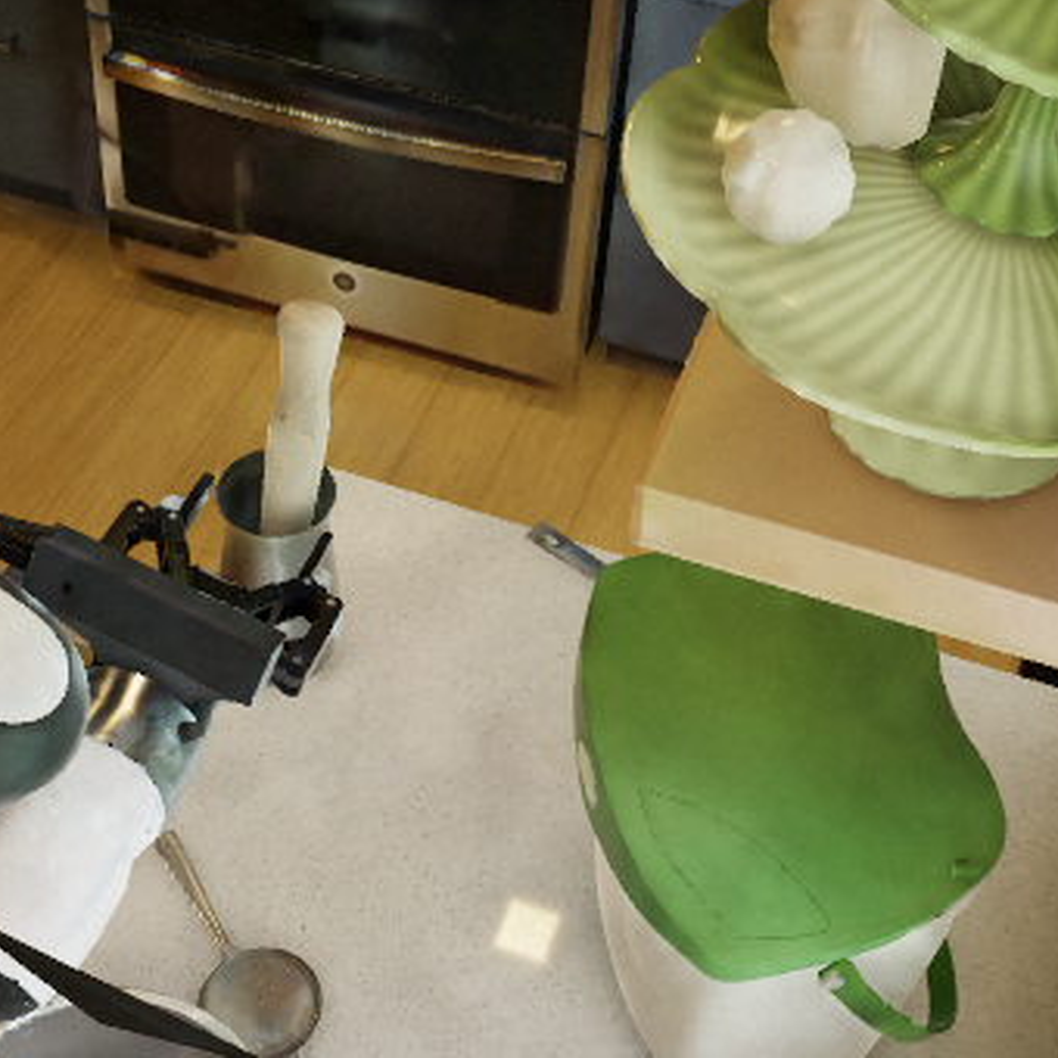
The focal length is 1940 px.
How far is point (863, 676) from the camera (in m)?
1.107
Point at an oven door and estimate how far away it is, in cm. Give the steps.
Position in the image: (294, 160)
Edge pixels: (99, 150), (593, 265)
Apparent size = √((593 - 99)² + (265 - 150)²) = 507 px
Physical size ≈ 74.5 cm
Distance = focal length · physical size / apparent size = 1940 · 74.5 / 507 = 285.1 cm
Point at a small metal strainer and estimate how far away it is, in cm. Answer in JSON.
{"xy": [244, 1000], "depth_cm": 115.7}
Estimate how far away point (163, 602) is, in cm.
98.6
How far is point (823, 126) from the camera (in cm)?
72.3
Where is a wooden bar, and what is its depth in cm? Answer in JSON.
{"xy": [290, 468], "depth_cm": 126.9}
